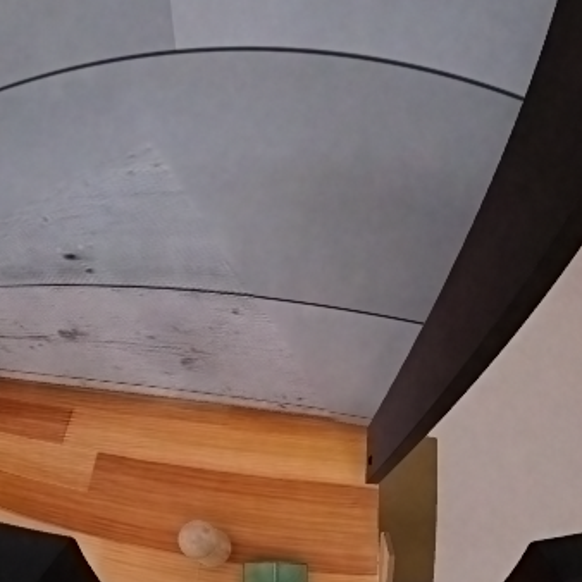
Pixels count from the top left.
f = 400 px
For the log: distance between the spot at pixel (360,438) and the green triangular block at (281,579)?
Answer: About 0.112 meters
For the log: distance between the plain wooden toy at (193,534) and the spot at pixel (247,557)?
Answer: About 0.065 meters
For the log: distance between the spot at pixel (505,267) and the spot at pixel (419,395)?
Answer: About 0.080 meters
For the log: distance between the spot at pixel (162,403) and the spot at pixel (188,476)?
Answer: About 0.059 meters
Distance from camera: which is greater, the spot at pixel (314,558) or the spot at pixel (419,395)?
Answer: The spot at pixel (314,558)
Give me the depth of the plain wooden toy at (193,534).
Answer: About 0.159 meters
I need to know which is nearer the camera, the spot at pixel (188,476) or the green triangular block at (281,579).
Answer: The green triangular block at (281,579)
